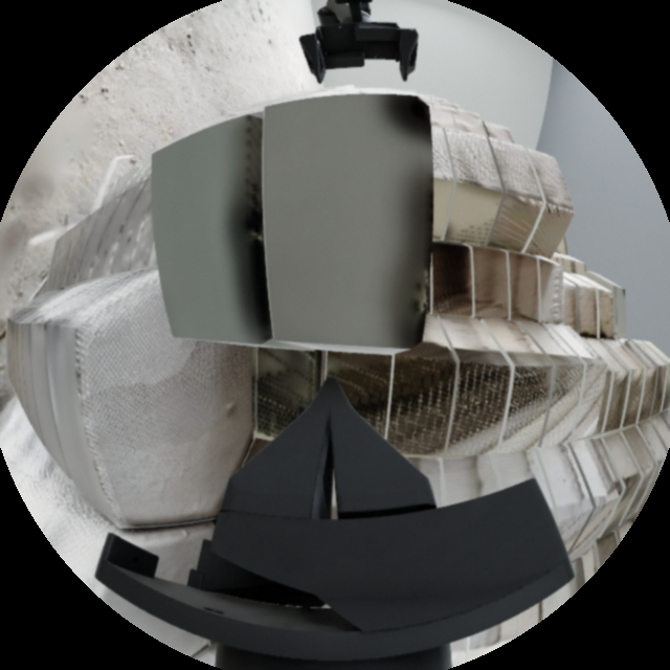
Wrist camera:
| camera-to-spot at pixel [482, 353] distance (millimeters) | 252 |
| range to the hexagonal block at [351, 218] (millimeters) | 89 |
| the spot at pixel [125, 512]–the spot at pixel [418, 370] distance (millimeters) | 280 |
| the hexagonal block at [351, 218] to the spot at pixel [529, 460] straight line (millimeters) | 336 |
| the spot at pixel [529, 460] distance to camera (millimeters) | 209 |
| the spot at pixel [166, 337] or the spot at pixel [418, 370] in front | spot at pixel [166, 337] |
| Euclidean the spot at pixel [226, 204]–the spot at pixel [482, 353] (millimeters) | 286 |
